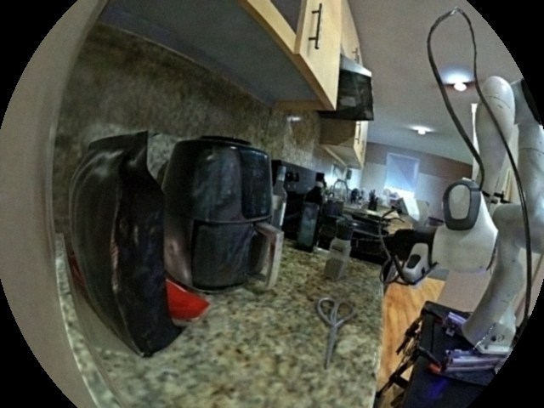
What's the camera's distance to the black bag at pixel (x=127, y=219)?
Answer:
approx. 7.2 in
the depth at the dark green glass bottle at pixel (x=306, y=240)?
Answer:
approx. 28.5 in
Estimate the distance between the camera and the point at (x=121, y=180).
Answer:
approx. 6.7 in
closer one? the black air fryer at pixel (x=213, y=193) / the point at (x=246, y=96)
Answer:
the black air fryer at pixel (x=213, y=193)
dist the dark green glass bottle at pixel (x=306, y=240) to the point at (x=147, y=117)?
Answer:
approx. 26.0 in
depth of the point at (x=425, y=206)
Answer:
approx. 13.7 in
How far does the scissors at pixel (x=334, y=309) lie from the point of view of this shot?
Answer:
approx. 14.8 in
